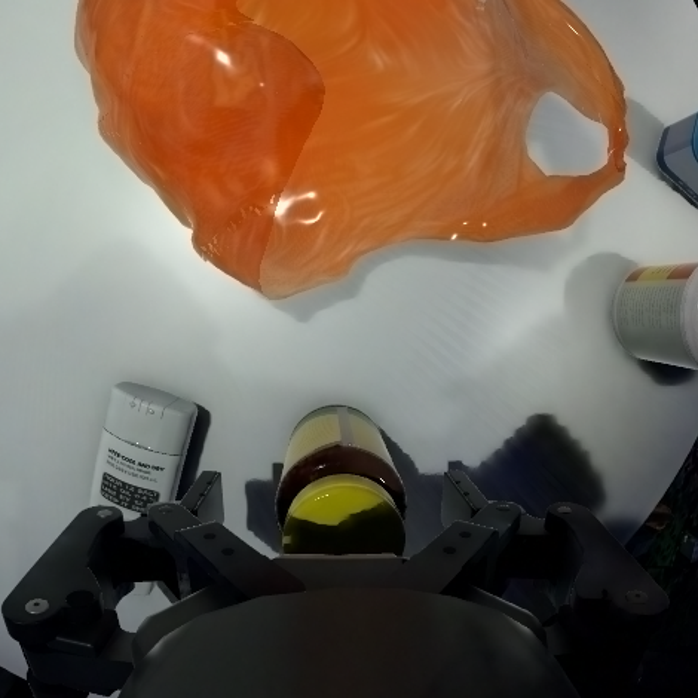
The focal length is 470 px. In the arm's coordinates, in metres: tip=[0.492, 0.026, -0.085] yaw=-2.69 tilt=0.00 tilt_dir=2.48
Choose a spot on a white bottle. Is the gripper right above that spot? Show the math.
White bottle: pixel (667, 321)
Where the gripper would land: (331, 474)
Offset right in the picture ≈ 0.165 m
Offset up in the picture ≈ 0.069 m
Picture right, in the arm's axes = (cos(yaw), sin(yaw)) = (cos(-2.69), sin(-2.69)) = (-0.900, -0.436)
Picture up, in the arm's axes = (-sin(yaw), cos(yaw)) = (0.436, -0.900)
Move = offset right · picture right + offset up · picture up = 0.165 · (-0.900, -0.436) + 0.069 · (0.436, -0.900) = (-0.118, -0.134) m
Target = tip + move = (0.492, 0.026) + (-0.118, -0.134) = (0.374, -0.108) m
Length of the move = √((-0.118)² + (-0.134)²) = 0.179 m
Lined up (within 0.02 m)? 0.179 ≥ 0.02, so no
